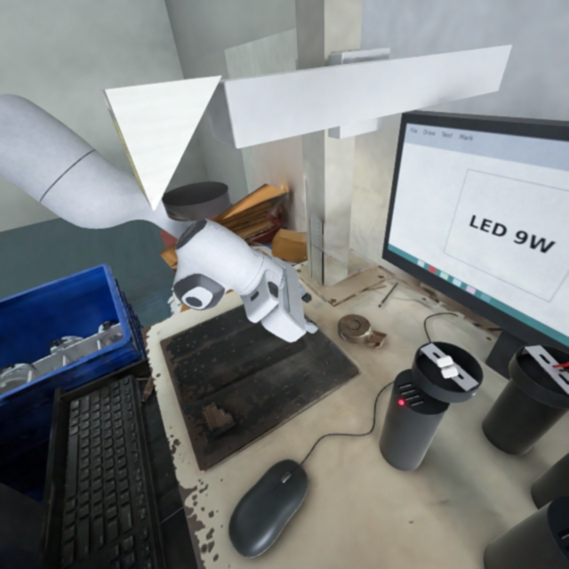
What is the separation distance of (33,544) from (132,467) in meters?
0.264

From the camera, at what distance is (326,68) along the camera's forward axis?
341 mm

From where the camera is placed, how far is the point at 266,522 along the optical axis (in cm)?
35.0

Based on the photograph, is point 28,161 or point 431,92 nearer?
point 28,161

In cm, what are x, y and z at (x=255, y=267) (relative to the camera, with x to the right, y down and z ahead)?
(-5.0, -3.0, 49.2)

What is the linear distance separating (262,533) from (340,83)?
1.852 feet

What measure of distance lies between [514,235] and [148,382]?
72.5cm

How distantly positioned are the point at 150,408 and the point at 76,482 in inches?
6.20

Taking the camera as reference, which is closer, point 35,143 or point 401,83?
point 35,143

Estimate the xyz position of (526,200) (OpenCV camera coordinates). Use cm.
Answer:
(30.6, -10.6, 35.8)

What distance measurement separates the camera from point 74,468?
50.1 cm

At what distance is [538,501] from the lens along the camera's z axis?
0.357m

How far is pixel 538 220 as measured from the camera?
356 millimetres

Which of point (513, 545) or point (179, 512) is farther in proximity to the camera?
point (179, 512)

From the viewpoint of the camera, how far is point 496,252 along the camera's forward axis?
1.356 feet

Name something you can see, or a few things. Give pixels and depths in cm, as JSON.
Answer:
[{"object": "dark cylinder", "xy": [530, 373], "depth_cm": 31.8}, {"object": "round brown disc", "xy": [358, 324], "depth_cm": 61.1}, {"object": "black mouse", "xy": [258, 534], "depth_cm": 34.3}, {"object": "black keyboard", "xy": [107, 473], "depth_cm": 49.0}]

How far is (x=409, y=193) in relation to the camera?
50.7 cm

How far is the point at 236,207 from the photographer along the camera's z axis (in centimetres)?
186.9
